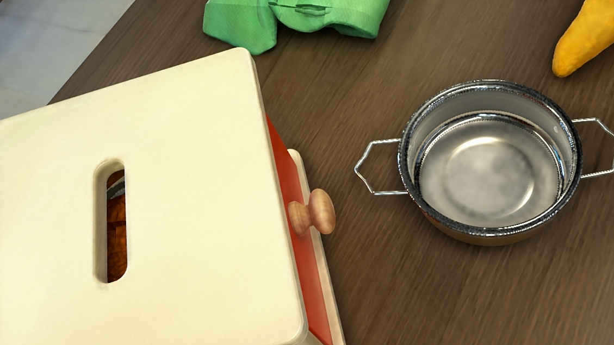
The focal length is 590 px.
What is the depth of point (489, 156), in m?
0.356
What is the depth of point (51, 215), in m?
0.258
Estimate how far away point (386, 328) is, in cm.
31.5
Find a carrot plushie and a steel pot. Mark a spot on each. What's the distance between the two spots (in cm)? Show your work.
Carrot plushie: at (608, 19), depth ≈ 36.3 cm
Steel pot: at (521, 157), depth ≈ 35.1 cm
Offset in the image plane ≈ 10.3 cm
Depth offset = 36.3 − 35.1 = 1.2 cm
Total distance = √(offset in the image plane² + depth offset²) = √(10.3² + 1.2²) = 10.4 cm
